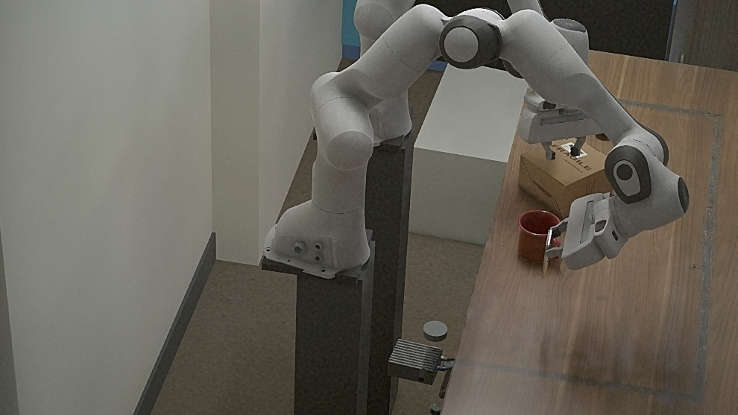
In three-dimensional space, how far apart are the spot at (x=408, y=75) and the spot at (x=705, y=179)? 92 cm.
In three-dimensional space, how far apart are the spot at (x=347, y=391) and the spot at (x=295, y=230)? 42 cm.
In three-dimensional space, how far apart are the spot at (x=689, y=162) and the spot at (x=426, y=13)? 96 cm.
The spot at (x=408, y=75) — depth? 371 cm.
Which of the spot at (x=426, y=13) and the spot at (x=689, y=162) is at the front, depth-wise? The spot at (x=426, y=13).
900 cm: is the spot at (x=347, y=391) farther than that from the camera? Nope.
What's the depth of the spot at (x=295, y=230) in this frame? 394 cm.
Is distance camera to the spot at (x=481, y=314) smaller than 800 cm? Yep.
